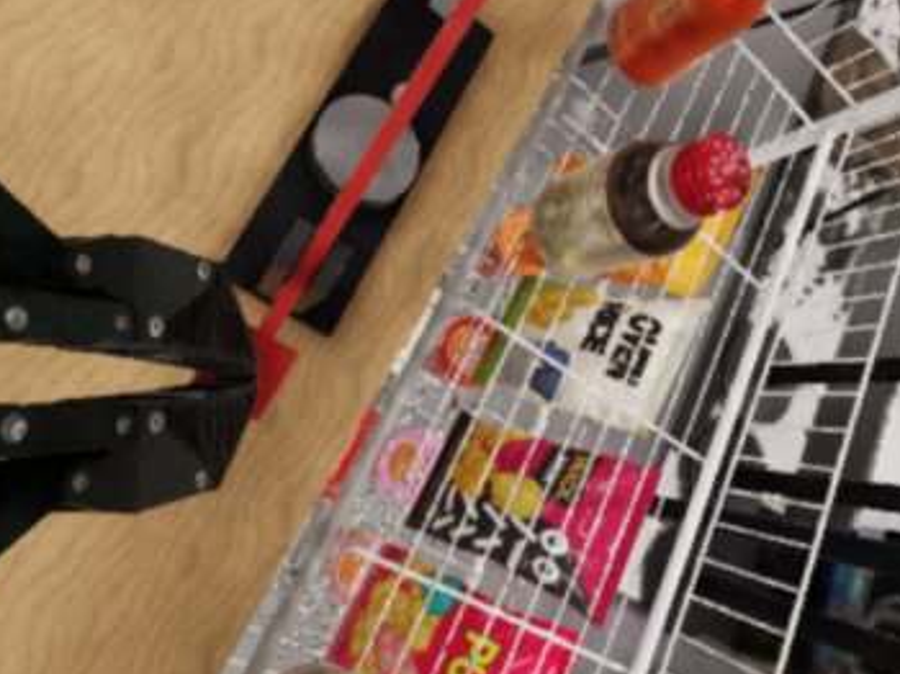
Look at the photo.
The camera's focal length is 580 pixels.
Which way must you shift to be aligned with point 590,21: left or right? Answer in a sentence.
The side of the gripper that point 590,21 is on is the right.
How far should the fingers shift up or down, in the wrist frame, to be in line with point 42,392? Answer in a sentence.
In the wrist camera image, the vertical offset of point 42,392 from the gripper's pointing line is 0.6 cm down.
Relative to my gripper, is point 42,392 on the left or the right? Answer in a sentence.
Relative to the end effector, point 42,392 falls on the left.
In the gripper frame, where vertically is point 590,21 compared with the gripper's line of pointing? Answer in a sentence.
In the tool frame, the up-or-down offset from the tool line to point 590,21 is 25.7 cm up.
